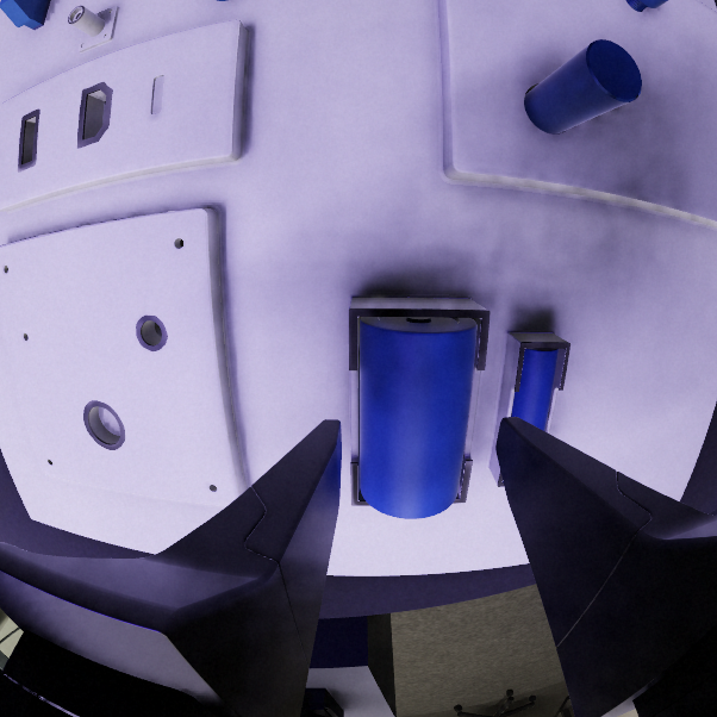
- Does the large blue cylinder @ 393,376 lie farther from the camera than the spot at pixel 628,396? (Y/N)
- N
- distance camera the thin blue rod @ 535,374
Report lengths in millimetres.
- The thin blue rod @ 535,374 sits about 113 millimetres away.
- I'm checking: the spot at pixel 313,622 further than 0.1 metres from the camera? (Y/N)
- N
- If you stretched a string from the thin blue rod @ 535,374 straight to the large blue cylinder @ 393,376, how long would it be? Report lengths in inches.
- It comes to 2.0 inches.
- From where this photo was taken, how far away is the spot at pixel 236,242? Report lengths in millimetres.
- The depth is 116 millimetres.
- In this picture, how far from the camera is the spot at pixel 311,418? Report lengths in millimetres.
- Estimated at 134 millimetres.
